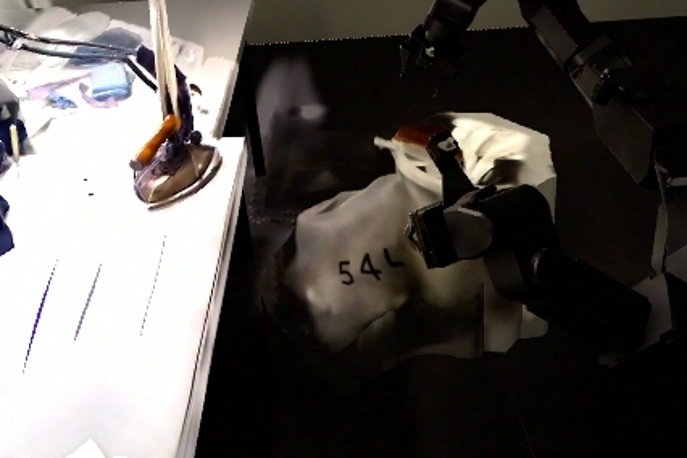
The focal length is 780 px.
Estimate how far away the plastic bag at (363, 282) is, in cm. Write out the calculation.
Real size ≈ 51.8 cm
Opposite edges: (335, 195), (391, 368)
Size in pixels = √((391 − 335)² + (368 − 195)²) = 182 px
Depth = focal length × real size / size in pixels = 780 × 51.8 / 182 = 222.0 cm
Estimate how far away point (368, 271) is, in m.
2.107
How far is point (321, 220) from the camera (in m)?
2.186
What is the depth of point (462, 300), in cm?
213.5
